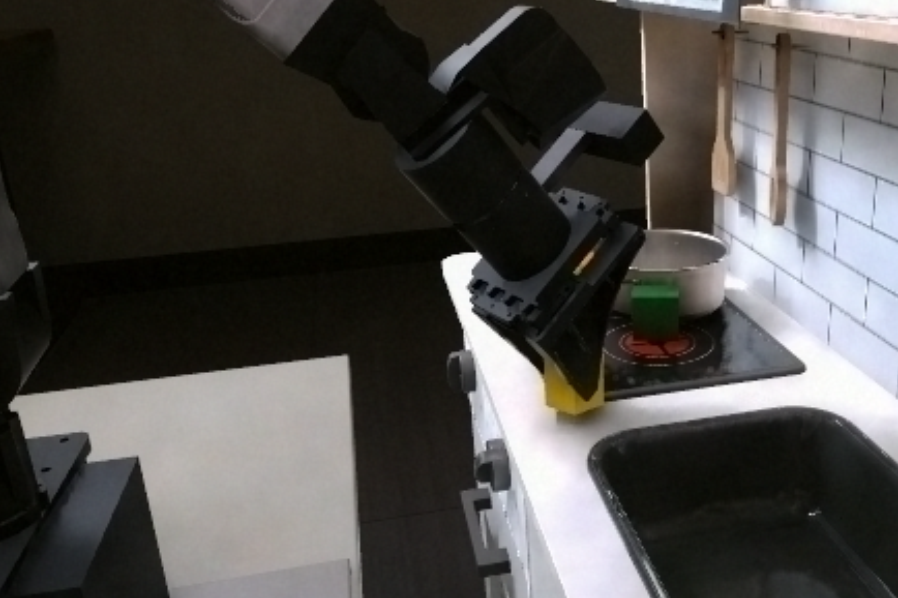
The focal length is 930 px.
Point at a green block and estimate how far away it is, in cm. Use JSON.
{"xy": [661, 309], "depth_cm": 74.1}
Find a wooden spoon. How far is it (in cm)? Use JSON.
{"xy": [783, 42], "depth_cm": 70.4}
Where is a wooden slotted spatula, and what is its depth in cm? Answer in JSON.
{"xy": [725, 143], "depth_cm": 83.9}
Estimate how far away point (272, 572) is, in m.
0.68
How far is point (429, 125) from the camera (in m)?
0.52
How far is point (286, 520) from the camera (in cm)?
75.3
